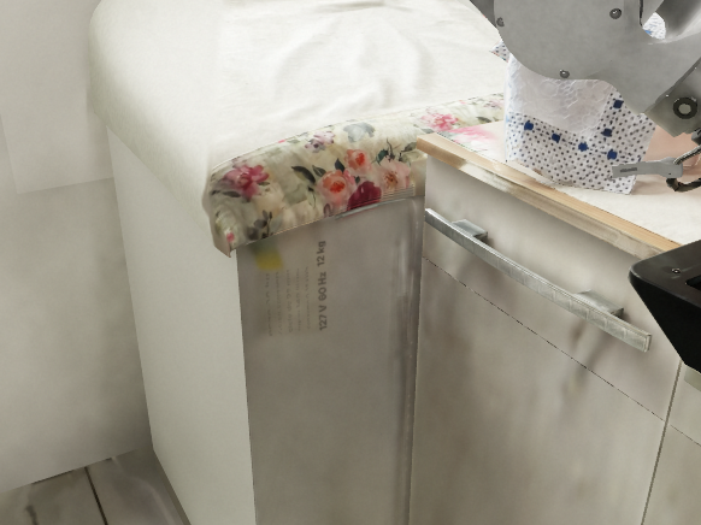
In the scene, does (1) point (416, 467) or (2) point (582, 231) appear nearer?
(2) point (582, 231)

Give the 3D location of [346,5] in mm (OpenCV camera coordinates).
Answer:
(-7, -426, 1295)

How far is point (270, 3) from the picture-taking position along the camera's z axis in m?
1.269

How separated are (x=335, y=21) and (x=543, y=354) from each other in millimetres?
699

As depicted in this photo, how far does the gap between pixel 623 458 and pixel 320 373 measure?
1.296 feet

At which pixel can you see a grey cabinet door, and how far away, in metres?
(504,426), 0.860 metres

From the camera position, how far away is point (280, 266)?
893 mm

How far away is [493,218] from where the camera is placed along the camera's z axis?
0.796 m

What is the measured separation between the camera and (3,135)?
52.78 inches

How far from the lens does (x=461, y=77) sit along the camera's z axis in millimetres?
1081

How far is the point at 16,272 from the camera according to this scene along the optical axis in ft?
4.745

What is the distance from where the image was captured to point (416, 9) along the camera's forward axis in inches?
50.91

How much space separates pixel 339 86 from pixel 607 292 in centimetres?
48.4

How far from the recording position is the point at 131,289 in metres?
1.471

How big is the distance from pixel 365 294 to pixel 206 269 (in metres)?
0.208

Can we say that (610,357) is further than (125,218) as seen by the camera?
No

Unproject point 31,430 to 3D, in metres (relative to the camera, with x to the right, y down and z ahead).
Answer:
(-0.666, 0.351, 1.592)

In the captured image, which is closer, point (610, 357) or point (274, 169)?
point (610, 357)
